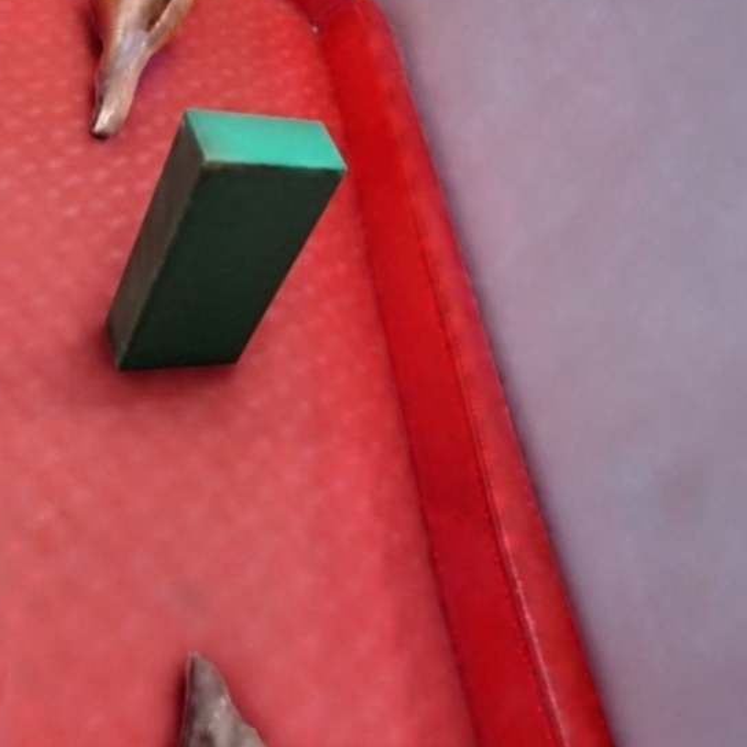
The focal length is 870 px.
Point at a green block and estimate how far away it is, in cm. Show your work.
Position in the image: (208, 238)
Edge pixels: (144, 217), (288, 272)
Span in the image = sqrt((288 - 144)**2 + (272 - 217)**2) = 154 px
True span ~ 3.1 cm
Distance = focal length * true span / span in the image = 870 * 3.1 / 154 = 17.5 cm
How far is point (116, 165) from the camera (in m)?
0.230
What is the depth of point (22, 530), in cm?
15.7
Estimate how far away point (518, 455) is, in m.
0.198
